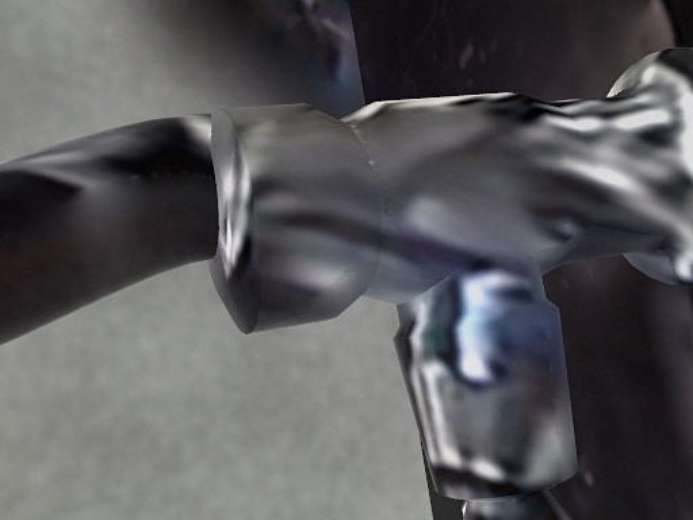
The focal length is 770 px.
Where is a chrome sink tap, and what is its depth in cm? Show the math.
Pixel: (607, 184)
Opposite edges: (450, 96), (450, 496)
Span in the image = 496 - 96 = 400 px
True span: about 5.6 cm
Distance from the camera = focal length * true span / span in the image = 770 * 5.6 / 400 = 10.8 cm
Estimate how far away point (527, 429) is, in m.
0.103
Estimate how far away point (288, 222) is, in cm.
9.2
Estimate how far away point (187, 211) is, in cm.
9.8
